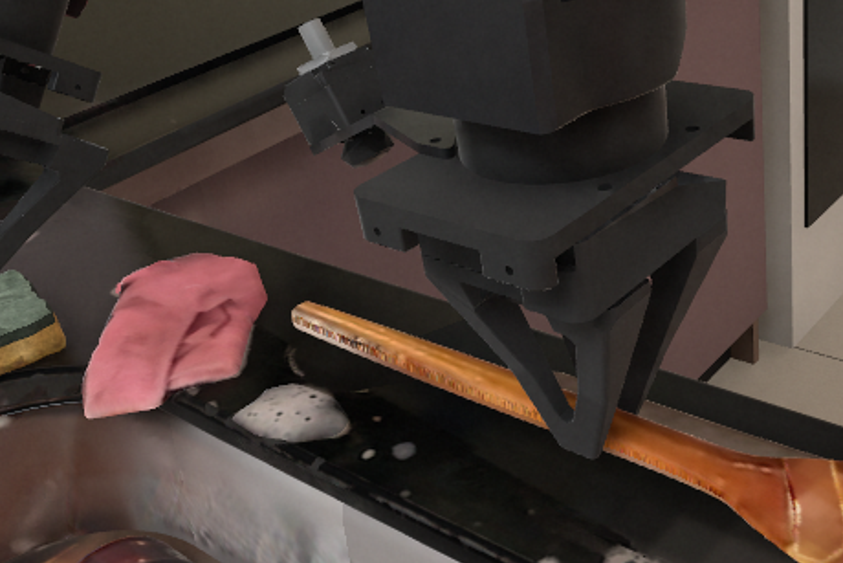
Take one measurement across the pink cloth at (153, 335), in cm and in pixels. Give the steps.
Real span ~ 9.2 cm
Opposite edges: (89, 363), (263, 289)
Span in the image = sqrt((263 - 89)**2 + (363 - 289)**2) = 189 px
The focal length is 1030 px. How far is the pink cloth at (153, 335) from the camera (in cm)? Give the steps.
Distance = focal length * real span / span in the image = 1030 * 9.2 / 189 = 50.1 cm
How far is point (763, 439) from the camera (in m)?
0.384
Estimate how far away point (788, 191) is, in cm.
182.5
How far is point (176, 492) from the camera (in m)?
0.521
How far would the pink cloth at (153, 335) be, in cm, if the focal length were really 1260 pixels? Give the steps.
Distance = focal length * real span / span in the image = 1260 * 9.2 / 189 = 61.3 cm
